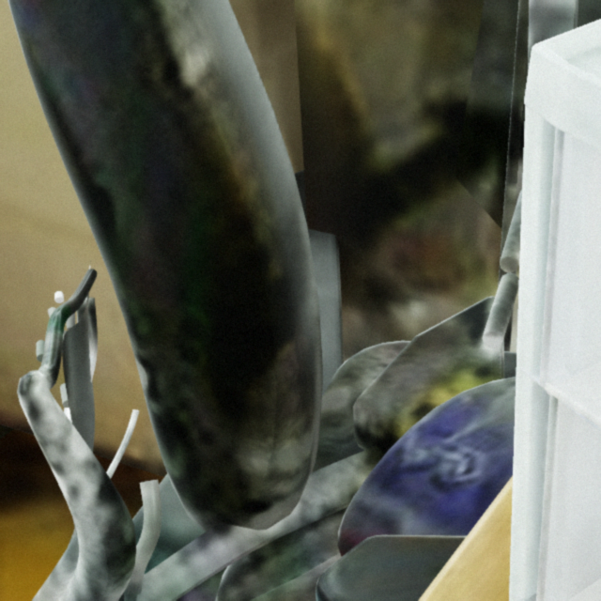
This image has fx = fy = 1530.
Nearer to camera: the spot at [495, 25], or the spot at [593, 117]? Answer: spot at [593, 117]
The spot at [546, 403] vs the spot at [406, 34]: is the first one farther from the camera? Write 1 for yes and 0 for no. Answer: 0
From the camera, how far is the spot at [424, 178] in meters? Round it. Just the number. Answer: 1.7
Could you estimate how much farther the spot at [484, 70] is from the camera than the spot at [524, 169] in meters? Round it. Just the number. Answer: 1.1
